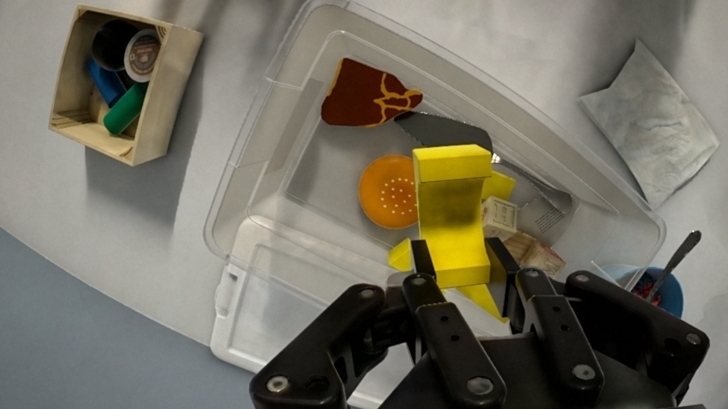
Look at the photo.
State whether the toy steak near (358, 98) appears left or right of the gripper. Left
Please tell me the depth of the toy steak near (358, 98) as seen from the camera. Roughly is fine. 0.30 metres
How far from the camera would you say the silver spoon near (678, 257) is? Roughly is fine. 0.30 metres
Gripper needs to go left or right to reach the silver spoon near (678, 257)? Right
According to the camera on the gripper, do we move up or down to point at the silver spoon near (678, 257)? Down
Give me the side offset to the crumpled white square near (628, 118), measured from the fingertips. Roughly is fine. 0.23 metres right
Along the approach axis only, how far from the fingertips to the crumpled white square near (628, 118)? Roughly is fine. 0.18 metres
Measure how far the toy steak near (358, 98) sits above or below the gripper's centerline in the wrist view. Roughly is fine. 0.07 metres up
